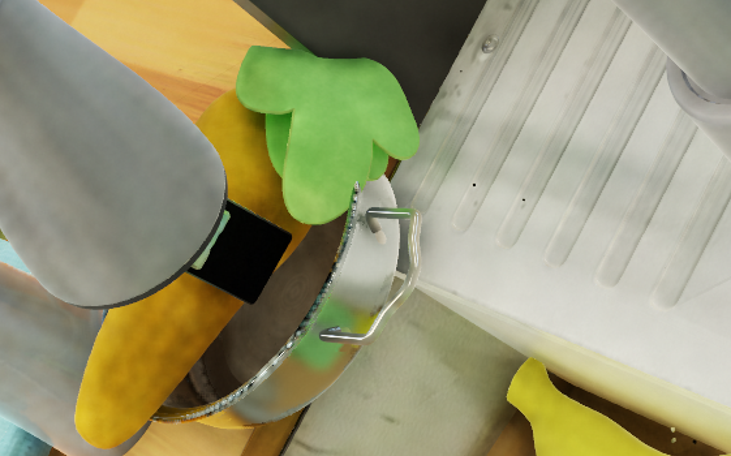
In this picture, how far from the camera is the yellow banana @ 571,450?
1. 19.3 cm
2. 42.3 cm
2
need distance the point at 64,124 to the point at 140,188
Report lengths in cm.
1.7 cm
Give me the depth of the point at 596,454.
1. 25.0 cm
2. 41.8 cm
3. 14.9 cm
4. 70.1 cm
2
